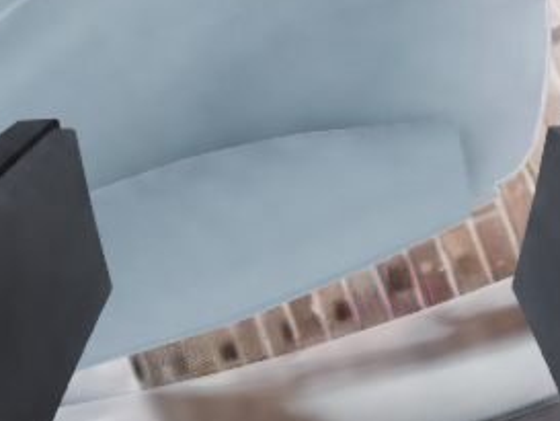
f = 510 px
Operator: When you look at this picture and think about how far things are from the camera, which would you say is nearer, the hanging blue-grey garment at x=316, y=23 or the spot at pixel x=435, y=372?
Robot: The hanging blue-grey garment at x=316, y=23.
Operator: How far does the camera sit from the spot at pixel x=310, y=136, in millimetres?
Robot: 164 millimetres.
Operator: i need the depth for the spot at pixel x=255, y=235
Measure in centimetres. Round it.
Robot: 16 centimetres.
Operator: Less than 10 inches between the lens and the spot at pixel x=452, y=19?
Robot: Yes.
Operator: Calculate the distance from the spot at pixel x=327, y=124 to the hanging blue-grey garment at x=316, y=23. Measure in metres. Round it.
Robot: 0.05 metres.
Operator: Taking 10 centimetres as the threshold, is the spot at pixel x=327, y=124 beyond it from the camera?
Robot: Yes.
